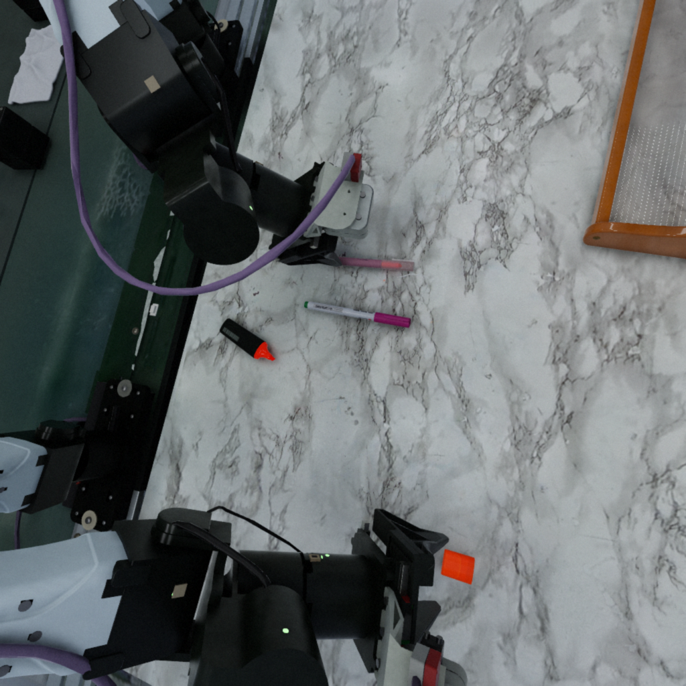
Tell me the distance from the viewpoint to the orange pen cap at (450,567). Measure in inches. Roughly is fine.
15 inches.
Between the rag at (39,51) and the white pen at (314,305), which is nearer the lens?
The white pen.
Tell me the distance from the viewpoint to the black highlighter pen at (247,341). Measure in inches. Roughly is fine.
20 inches.
Between the black highlighter pen at (247,341) and the orange pen cap at (450,567), how far is it in inches? Roughly is fine.
14 inches.
